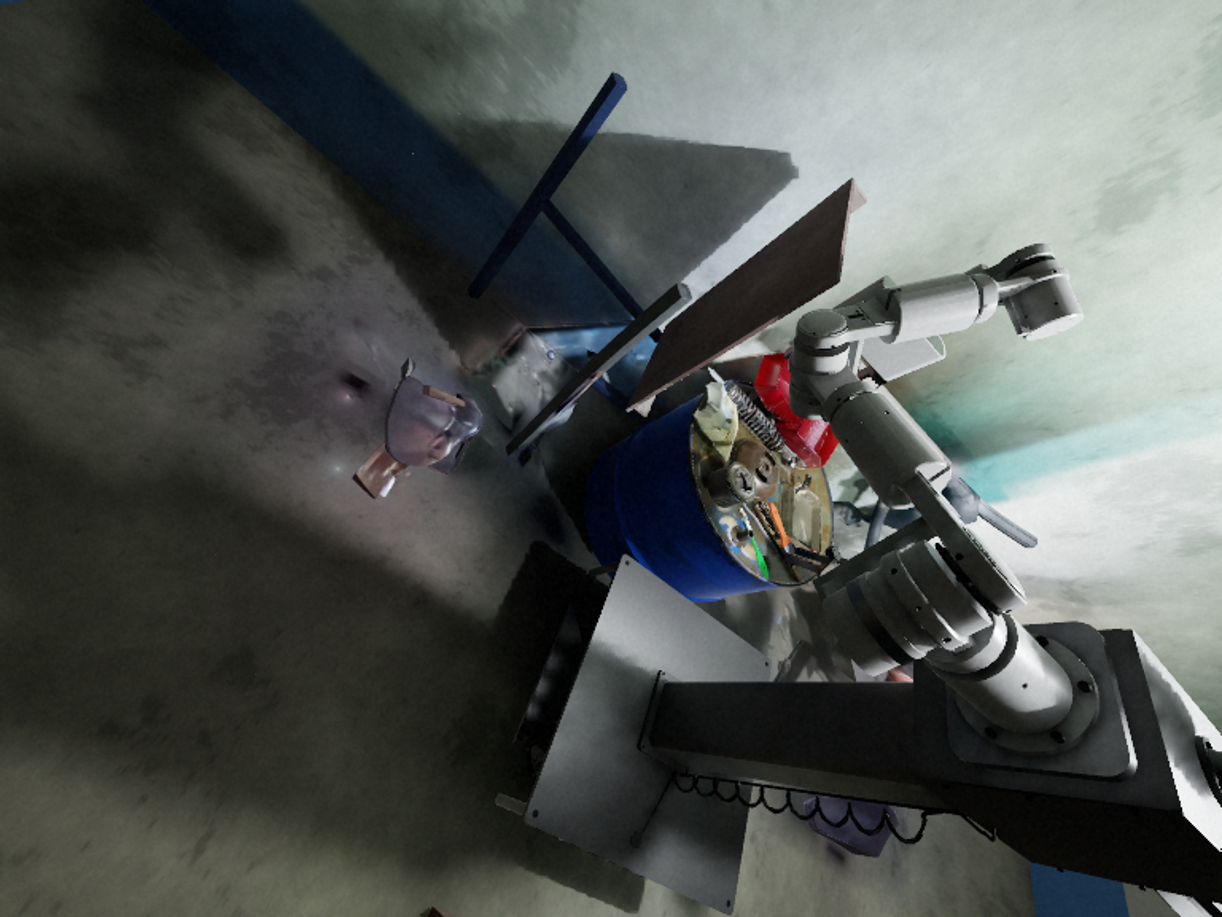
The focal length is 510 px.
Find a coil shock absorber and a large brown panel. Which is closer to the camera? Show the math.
Coil shock absorber: at (766, 435), depth ~ 139.6 cm
Large brown panel: at (817, 239), depth ~ 91.6 cm
Comparison: 91.6 < 139.6
Answer: large brown panel
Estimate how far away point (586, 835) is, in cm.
97.7
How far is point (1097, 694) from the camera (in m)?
0.506
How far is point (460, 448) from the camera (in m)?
1.322
